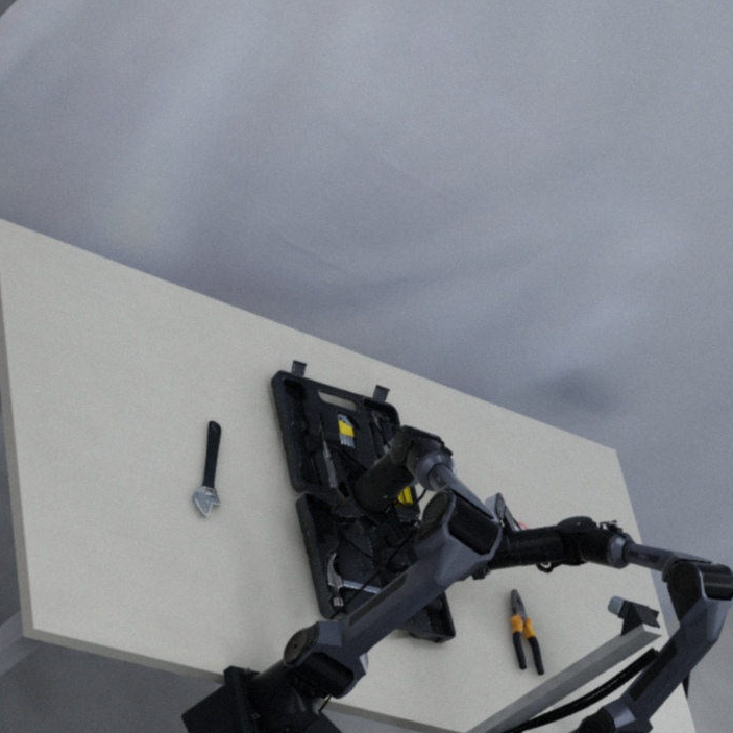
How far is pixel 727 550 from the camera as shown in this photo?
499.7cm

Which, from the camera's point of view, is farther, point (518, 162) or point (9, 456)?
point (518, 162)

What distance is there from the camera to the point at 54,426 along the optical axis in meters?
3.14

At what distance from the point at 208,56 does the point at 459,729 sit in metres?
1.13

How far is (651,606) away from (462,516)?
1.14 m

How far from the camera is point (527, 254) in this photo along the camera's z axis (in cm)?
405.3

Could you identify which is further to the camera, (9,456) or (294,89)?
(294,89)

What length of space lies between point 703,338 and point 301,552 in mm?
1290

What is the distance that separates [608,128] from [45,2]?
1.03m

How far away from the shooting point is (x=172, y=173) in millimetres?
3726

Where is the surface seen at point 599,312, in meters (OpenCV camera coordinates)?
(0.443, -0.103, 4.225)

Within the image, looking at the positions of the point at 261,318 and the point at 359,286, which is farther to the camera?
the point at 359,286

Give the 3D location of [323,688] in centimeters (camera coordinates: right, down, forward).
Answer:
(-5.8, 44.0, 302.9)

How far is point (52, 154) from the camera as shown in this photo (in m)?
3.63

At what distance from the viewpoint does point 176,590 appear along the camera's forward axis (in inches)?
123.29

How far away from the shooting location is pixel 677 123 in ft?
12.62

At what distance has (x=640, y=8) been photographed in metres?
3.62

